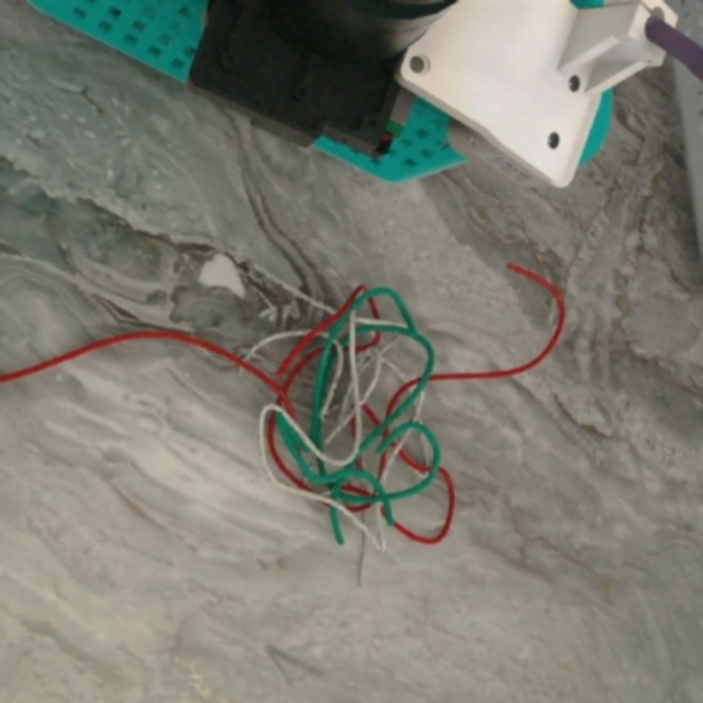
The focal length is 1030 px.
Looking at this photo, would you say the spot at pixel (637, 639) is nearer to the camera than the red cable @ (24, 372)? Nope.
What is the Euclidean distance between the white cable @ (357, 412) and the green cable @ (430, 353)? 4.3 centimeters.
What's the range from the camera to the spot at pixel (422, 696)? 43.2 centimeters.
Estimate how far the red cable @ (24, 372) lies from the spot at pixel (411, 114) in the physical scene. 18.2 centimeters.
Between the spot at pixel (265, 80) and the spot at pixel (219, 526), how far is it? 18.8 centimeters.
